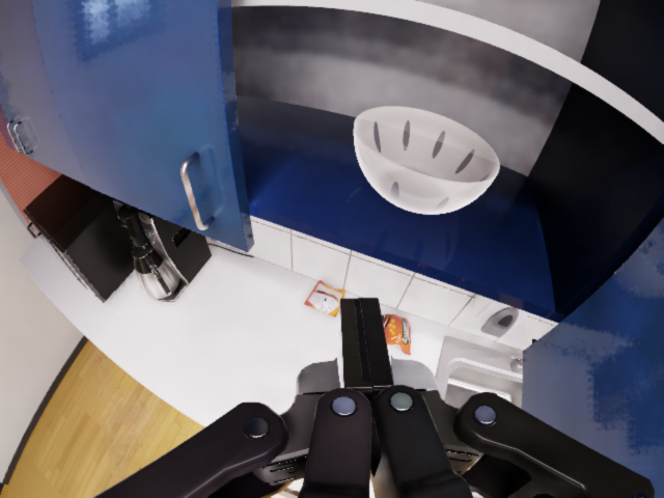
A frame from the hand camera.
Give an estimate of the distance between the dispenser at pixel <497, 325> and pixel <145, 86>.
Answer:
90.2 cm
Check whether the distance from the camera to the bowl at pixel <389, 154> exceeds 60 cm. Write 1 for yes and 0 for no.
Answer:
0
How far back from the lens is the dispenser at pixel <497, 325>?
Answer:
71.5 cm
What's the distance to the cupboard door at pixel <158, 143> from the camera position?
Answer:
31.4 cm
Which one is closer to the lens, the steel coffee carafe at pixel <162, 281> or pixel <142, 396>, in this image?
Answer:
The steel coffee carafe at pixel <162, 281>
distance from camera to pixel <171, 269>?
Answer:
93.7 cm
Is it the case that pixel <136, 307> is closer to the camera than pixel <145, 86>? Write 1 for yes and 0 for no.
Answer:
0
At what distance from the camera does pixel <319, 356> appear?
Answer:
88.9 cm
